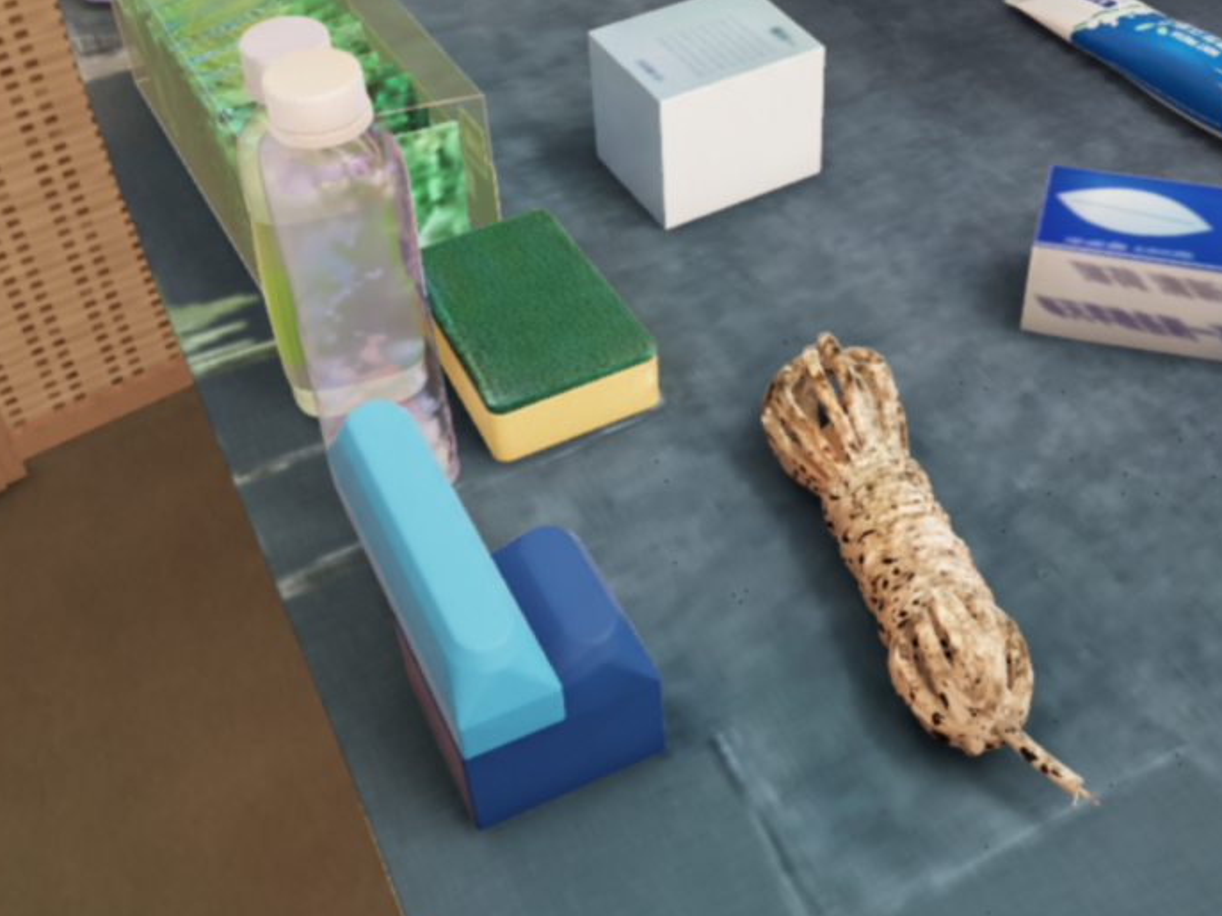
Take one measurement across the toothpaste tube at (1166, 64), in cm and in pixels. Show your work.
True size ≈ 3.8 cm
Edges: (1149, 93), (1190, 25)
Size in the image = √((1190 − 1149)² + (93 − 25)²) = 79 px
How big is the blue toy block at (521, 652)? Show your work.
True size ≈ 13.0 cm
Edges: (415, 420), (583, 785)
Size in the image = √((583 − 415)² + (785 − 420)²) = 402 px
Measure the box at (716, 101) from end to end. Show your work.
True size ≈ 11.4 cm
Edges: (596, 140), (823, 68)
Size in the image = √((823 − 596)² + (140 − 68)²) = 238 px
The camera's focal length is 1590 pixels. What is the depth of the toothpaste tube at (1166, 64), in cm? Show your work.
Depth = focal length × true size / size in the image = 1590 × 3.8 / 79 = 76.5 cm
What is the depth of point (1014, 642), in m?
0.50
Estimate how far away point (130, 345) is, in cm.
160.7
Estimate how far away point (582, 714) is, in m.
0.48
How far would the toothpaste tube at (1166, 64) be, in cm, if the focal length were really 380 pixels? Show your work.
Depth = focal length × true size / size in the image = 380 × 3.8 / 79 = 18.3 cm
